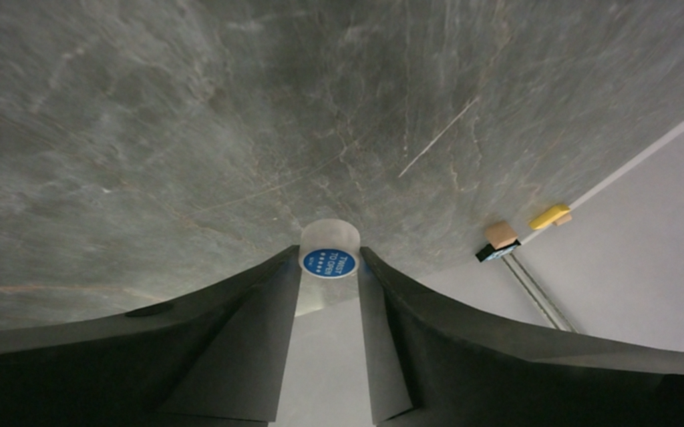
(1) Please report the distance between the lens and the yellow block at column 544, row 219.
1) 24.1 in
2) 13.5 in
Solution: 2) 13.5 in
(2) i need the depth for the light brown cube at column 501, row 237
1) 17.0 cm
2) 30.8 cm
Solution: 2) 30.8 cm
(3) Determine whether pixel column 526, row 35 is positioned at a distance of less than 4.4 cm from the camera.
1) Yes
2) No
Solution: 2) No
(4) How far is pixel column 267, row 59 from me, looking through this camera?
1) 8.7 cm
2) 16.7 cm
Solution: 1) 8.7 cm
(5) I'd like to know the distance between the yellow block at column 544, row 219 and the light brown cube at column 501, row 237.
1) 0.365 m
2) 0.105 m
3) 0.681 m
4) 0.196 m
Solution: 2) 0.105 m
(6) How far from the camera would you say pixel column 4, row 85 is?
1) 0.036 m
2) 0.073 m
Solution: 2) 0.073 m
